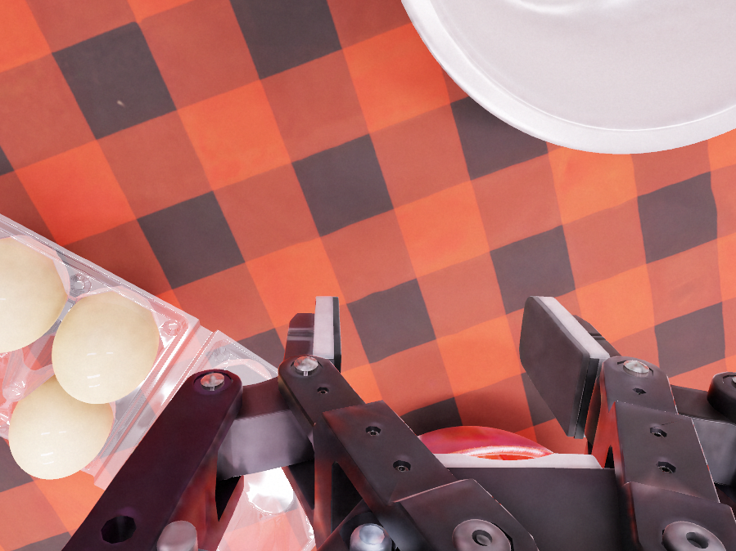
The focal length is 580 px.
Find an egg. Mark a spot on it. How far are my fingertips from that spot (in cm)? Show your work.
Where the fingertips would meet: at (426, 322), depth ≈ 17.3 cm
Egg: at (109, 352), depth ≈ 23.9 cm
Forward = object depth - fingertip depth = 23.9 - 17.3 = 6.6 cm
Right of the fingertips ≈ -11.8 cm
Down from the fingertips ≈ 1.9 cm
Total distance = sqrt(forward^2 + right^2 + down^2) = sqrt(6.6^2 + (-11.8)^2 + 1.9^2) = 13.7 cm
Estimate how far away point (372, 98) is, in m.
0.274
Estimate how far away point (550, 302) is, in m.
0.158
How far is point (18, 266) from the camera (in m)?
0.237
